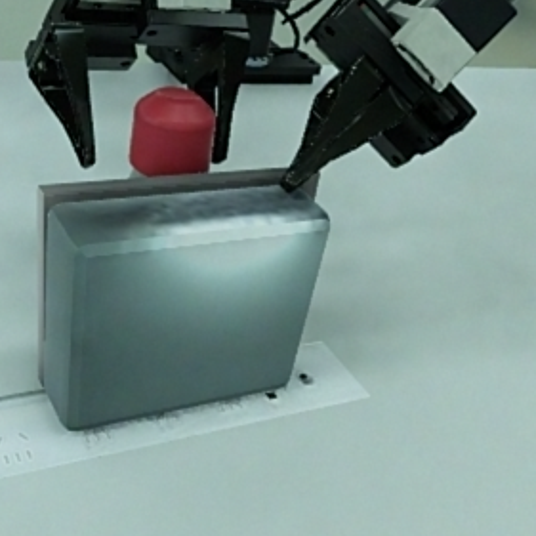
| estimated 3D distance, the grey upright container seen at 206,296 to the bottle seen at 185,126 | 9.7 cm |
| the grey upright container seen at 206,296 width (real) | 15.7 cm |
